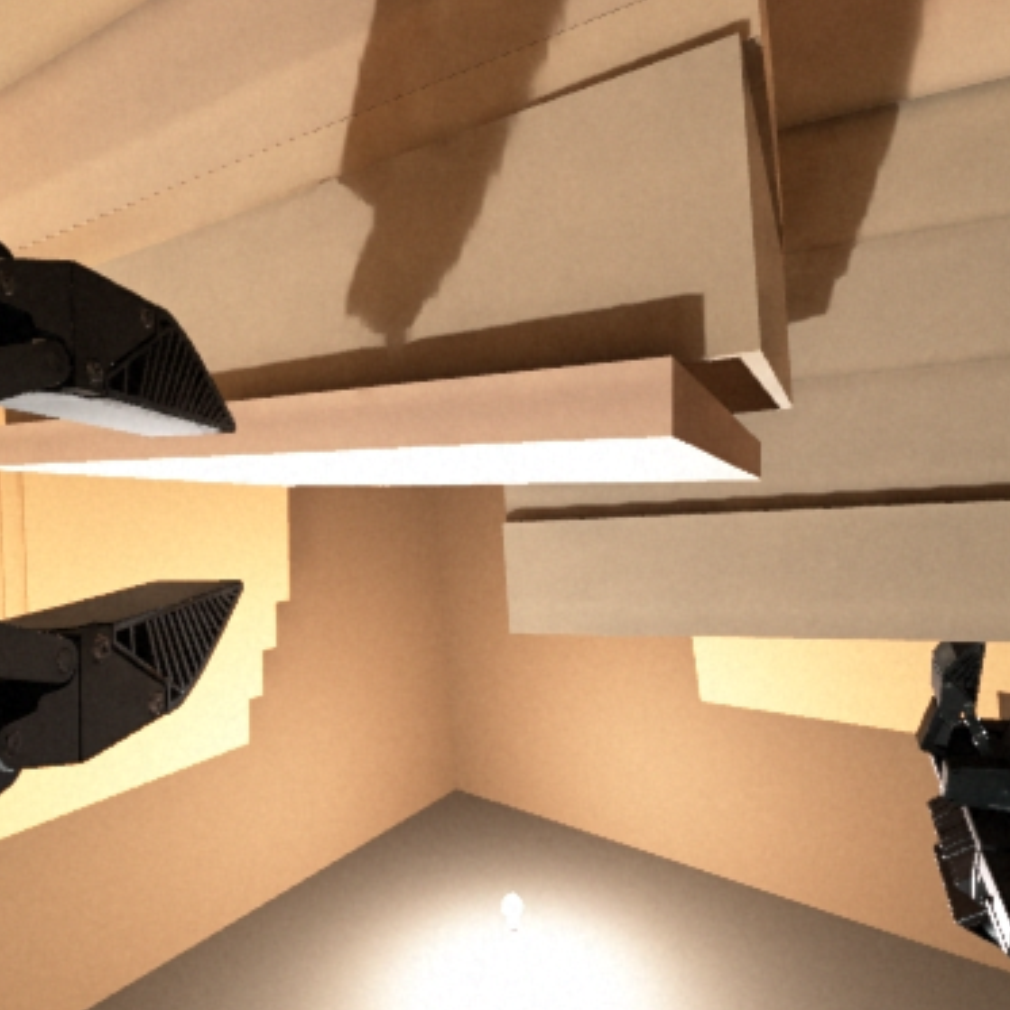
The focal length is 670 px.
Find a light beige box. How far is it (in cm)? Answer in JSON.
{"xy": [900, 597], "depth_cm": 40.5}
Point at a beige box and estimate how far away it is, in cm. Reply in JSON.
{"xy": [949, 307], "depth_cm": 40.1}
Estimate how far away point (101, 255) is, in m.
0.30
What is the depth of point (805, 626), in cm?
42.4
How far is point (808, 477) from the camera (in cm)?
42.9
